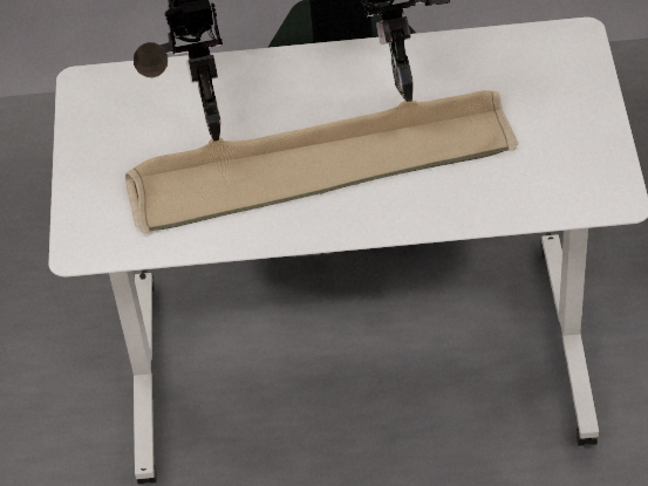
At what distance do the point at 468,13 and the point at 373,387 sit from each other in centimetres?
131.8

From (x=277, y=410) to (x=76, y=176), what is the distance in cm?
86.7

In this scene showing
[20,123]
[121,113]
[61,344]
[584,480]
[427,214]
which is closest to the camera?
[427,214]

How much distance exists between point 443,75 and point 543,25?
0.866 ft

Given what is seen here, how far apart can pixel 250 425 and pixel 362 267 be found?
0.543 meters

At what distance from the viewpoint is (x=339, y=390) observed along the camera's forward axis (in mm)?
4264

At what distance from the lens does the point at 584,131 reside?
367.7cm

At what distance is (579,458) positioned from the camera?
4106 millimetres

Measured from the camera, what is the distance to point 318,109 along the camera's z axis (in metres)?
3.768

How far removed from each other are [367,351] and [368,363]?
35 millimetres

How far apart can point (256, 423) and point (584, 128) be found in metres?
1.099

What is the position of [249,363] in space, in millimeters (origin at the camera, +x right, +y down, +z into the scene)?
(-182, 293, 4329)

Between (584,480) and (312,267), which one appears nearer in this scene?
(584,480)

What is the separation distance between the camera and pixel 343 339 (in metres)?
4.361

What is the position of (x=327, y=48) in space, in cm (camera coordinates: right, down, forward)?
(0.8, -42.4, 388.8)

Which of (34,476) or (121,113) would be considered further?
(34,476)

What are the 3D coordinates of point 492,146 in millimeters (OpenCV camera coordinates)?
(345, -197, 3659)

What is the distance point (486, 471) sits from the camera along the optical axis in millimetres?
4097

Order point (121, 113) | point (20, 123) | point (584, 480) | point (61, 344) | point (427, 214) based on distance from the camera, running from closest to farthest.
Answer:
point (427, 214)
point (121, 113)
point (584, 480)
point (61, 344)
point (20, 123)

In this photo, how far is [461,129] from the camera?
3698 mm

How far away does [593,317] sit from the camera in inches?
171.71

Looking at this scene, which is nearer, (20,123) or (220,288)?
(220,288)

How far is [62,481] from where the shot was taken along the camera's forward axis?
414.0 cm
